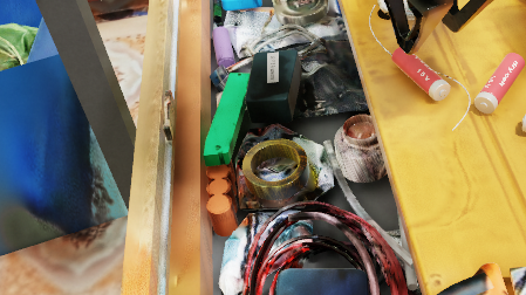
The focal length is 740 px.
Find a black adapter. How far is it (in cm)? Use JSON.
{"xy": [268, 70], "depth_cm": 68.9}
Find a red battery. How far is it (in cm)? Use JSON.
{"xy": [509, 76], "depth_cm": 49.3}
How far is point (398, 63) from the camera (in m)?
0.52
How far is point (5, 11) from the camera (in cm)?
144.7
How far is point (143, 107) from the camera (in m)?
0.60
